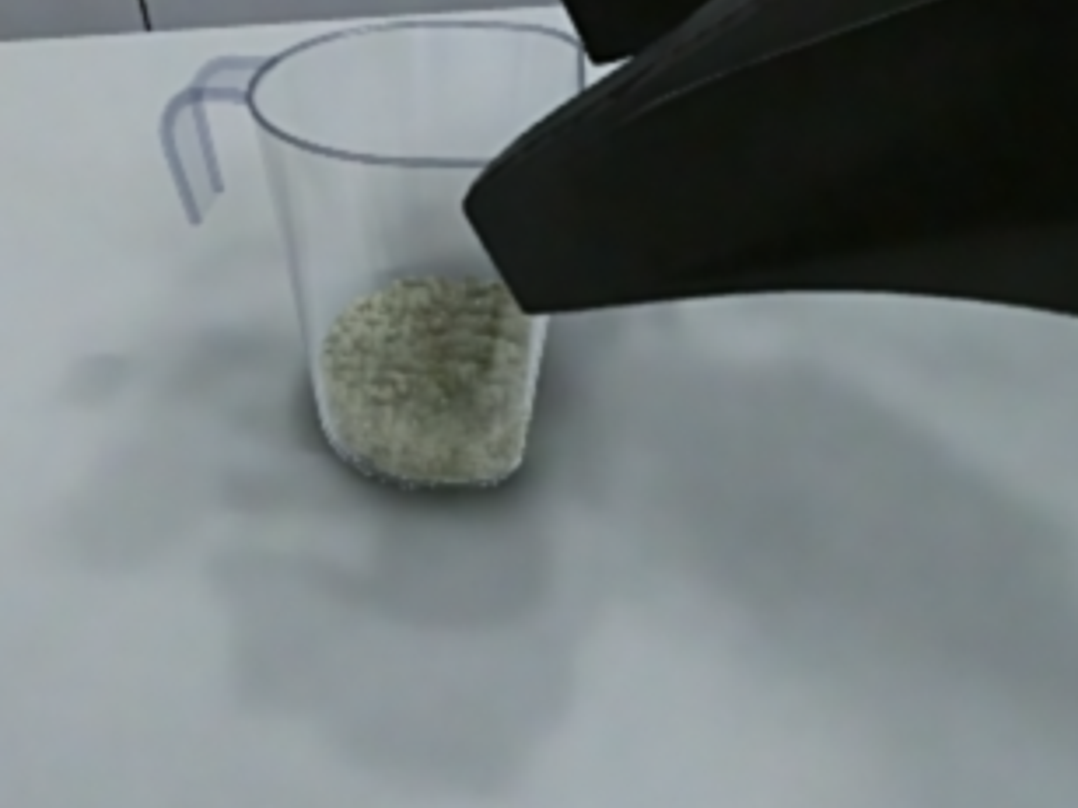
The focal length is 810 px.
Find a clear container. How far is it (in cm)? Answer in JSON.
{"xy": [386, 278], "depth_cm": 13.9}
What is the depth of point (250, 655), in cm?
14.8
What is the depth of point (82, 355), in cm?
21.6
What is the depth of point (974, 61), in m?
0.082
